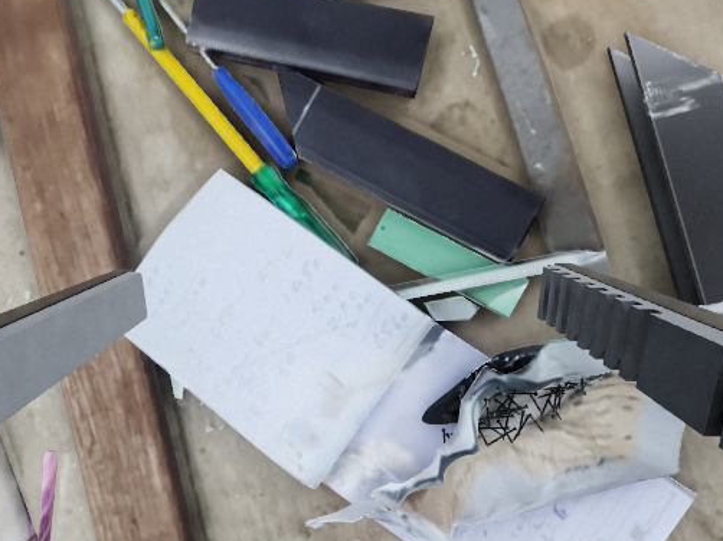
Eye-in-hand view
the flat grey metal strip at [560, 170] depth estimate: 230 mm.
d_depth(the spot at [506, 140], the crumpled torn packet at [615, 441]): 31 mm.
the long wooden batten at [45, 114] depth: 214 mm.
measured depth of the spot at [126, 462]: 208 mm.
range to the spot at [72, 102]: 215 mm.
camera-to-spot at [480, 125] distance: 235 mm.
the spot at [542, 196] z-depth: 219 mm.
